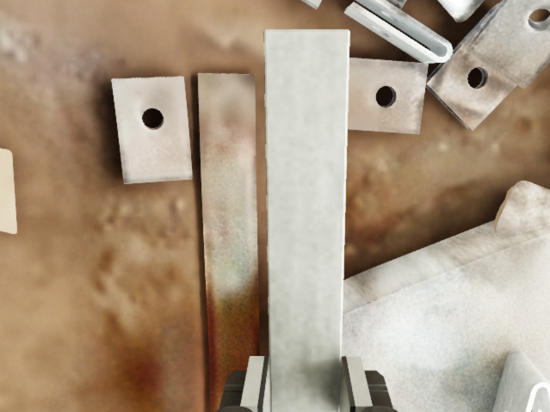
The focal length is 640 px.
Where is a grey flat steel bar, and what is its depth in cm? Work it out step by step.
Position in the image: (299, 253)
Opposite edges: (267, 259), (344, 259)
Apparent size = 344 - 267 = 77 px
Physical size ≈ 2.5 cm
Distance = focal length * physical size / apparent size = 640 * 2.5 / 77 = 20.8 cm
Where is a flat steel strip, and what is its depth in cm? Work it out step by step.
Position in the image: (221, 249)
Opposite edges: (203, 247), (257, 246)
Apparent size = sqrt((257 - 203)^2 + (247 - 246)^2) = 54 px
Physical size ≈ 2.4 cm
Distance = focal length * physical size / apparent size = 640 * 2.4 / 54 = 28.4 cm
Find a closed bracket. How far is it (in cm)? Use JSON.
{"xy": [510, 54], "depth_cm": 25.4}
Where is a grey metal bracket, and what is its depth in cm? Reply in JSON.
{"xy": [522, 375], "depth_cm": 25.4}
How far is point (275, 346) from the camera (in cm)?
21.6
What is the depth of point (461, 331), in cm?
26.7
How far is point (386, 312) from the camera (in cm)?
26.4
